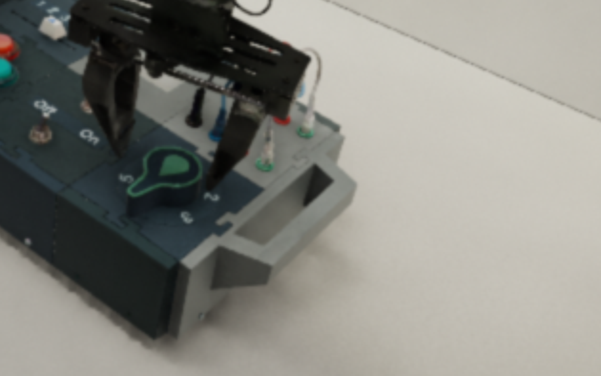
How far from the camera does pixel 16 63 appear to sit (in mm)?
719

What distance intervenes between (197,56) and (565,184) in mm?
479

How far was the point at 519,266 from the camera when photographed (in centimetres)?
80.1

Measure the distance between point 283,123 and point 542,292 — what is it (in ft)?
0.86

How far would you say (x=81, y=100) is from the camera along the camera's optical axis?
0.70 m

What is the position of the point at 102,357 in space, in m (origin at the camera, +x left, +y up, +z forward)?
(0.138, -0.118, 0.638)

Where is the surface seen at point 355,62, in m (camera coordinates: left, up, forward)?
(-0.059, 0.135, 0.983)

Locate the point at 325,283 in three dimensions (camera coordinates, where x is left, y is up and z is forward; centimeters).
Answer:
(-1.9, -7.6, 73.7)

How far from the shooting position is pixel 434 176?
0.87 metres

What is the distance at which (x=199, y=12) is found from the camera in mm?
538

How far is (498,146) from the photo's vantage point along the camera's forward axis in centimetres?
92.5

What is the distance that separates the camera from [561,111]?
39.21 inches

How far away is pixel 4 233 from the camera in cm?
70.1

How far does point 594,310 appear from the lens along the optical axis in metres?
0.78

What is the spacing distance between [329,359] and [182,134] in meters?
0.20

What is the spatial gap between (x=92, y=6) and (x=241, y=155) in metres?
0.13

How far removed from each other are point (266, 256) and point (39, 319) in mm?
172
